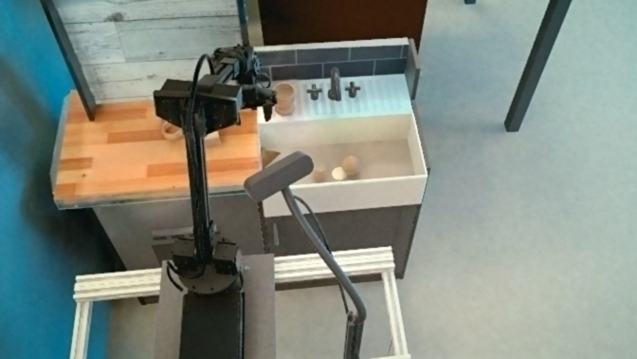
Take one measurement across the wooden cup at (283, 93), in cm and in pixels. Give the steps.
Actual size ≈ 7.1 cm
Opposite edges: (282, 82), (287, 115)
Size in pixels = √((287 − 282)² + (115 − 82)²) = 33 px
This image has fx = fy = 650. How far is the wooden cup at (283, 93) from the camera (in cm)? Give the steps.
Distance = focal length × actual size / size in pixels = 650 × 7.1 / 33 = 139.8 cm
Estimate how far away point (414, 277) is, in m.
1.781
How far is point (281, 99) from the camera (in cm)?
135.0
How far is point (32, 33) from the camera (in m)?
1.408
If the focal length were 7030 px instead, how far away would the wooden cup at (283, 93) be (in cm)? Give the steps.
Distance = focal length × actual size / size in pixels = 7030 × 7.1 / 33 = 1512.5 cm
